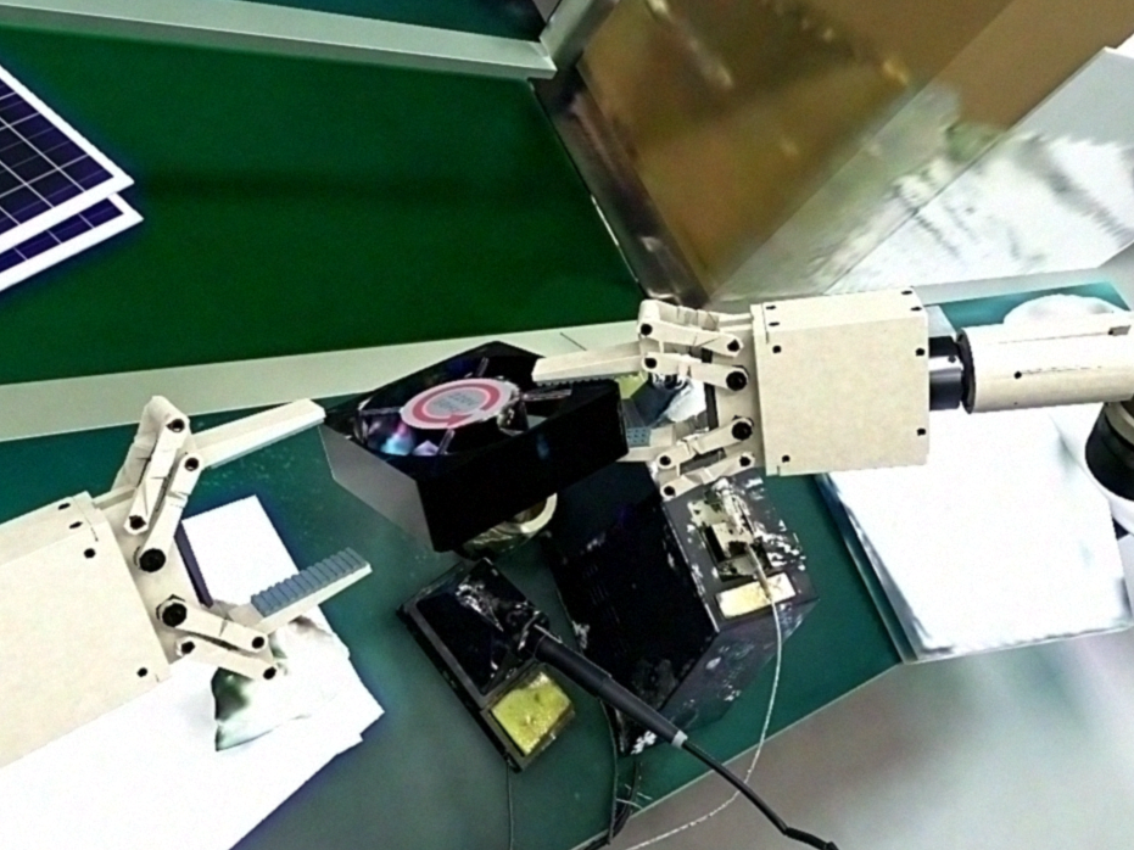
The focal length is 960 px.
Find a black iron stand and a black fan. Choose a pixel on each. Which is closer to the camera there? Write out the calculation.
Black iron stand: at (485, 643), depth ≈ 72.6 cm
Black fan: at (471, 418), depth ≈ 47.8 cm
Compare the depths: 47.8 < 72.6
Answer: black fan
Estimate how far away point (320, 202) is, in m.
0.97
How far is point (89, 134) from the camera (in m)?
0.87
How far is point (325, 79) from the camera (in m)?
1.08
